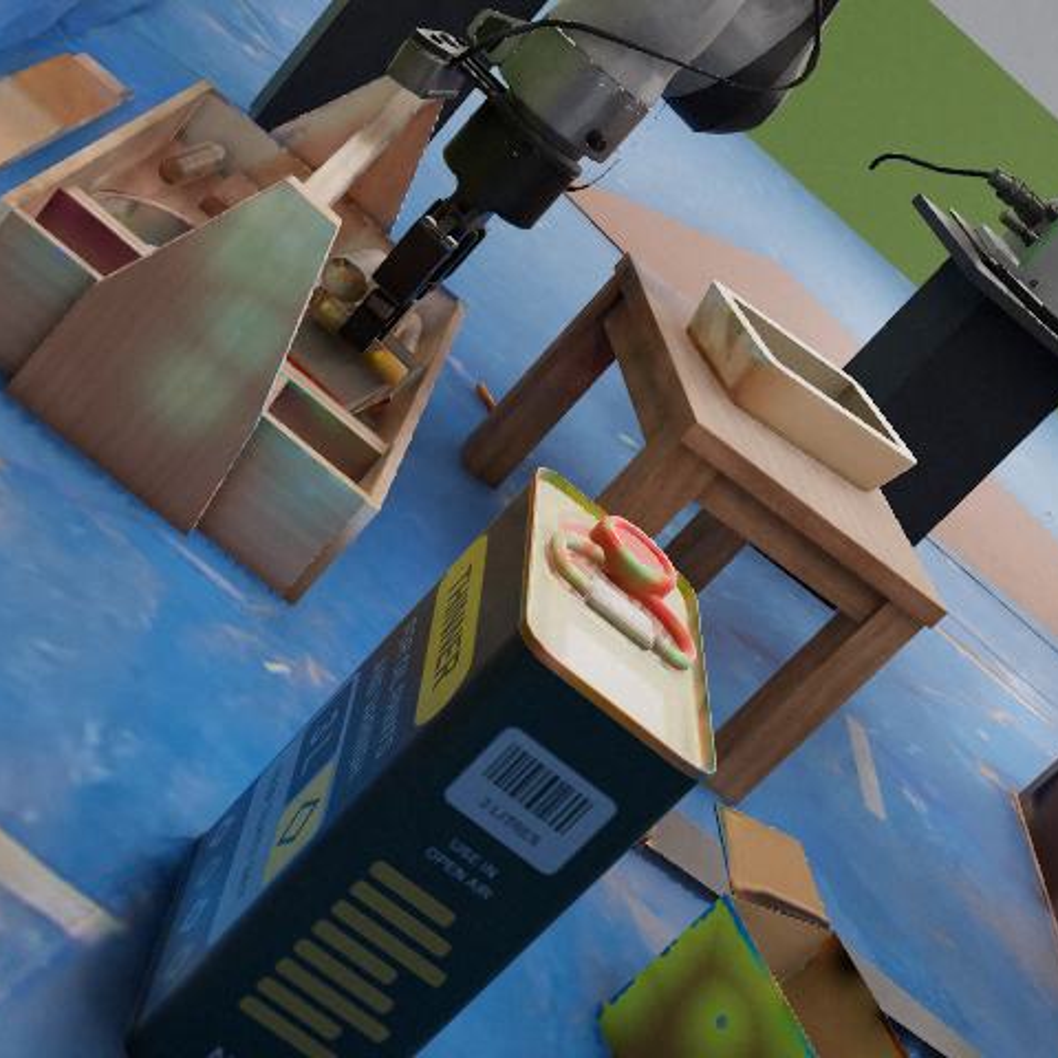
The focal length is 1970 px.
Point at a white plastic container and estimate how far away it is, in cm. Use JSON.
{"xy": [810, 415], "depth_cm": 132.9}
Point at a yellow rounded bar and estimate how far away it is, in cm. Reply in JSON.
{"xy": [382, 364], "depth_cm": 127.4}
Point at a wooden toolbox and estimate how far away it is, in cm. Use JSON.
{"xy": [223, 450], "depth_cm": 107.6}
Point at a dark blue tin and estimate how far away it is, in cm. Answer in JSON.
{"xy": [521, 653], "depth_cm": 66.9}
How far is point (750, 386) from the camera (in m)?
1.304
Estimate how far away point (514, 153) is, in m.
1.207
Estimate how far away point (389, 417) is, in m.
1.337
